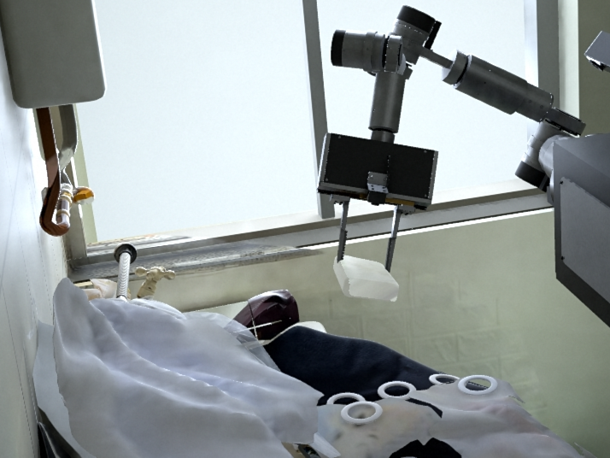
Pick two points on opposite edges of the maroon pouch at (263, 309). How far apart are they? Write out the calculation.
Real size: about 6.8 cm
Edges: (255, 296), (279, 333)
Size in the image = sqrt((279 - 255)^2 + (333 - 296)^2) = 44 px
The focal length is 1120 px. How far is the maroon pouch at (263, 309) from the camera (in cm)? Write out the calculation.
Depth = focal length * real size / size in the image = 1120 * 6.8 / 44 = 173.1 cm
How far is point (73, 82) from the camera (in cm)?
165.1
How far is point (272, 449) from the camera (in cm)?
136.1
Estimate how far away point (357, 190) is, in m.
1.562
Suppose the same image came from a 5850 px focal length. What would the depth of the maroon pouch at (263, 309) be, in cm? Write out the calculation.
Depth = focal length * real size / size in the image = 5850 * 6.8 / 44 = 904.1 cm
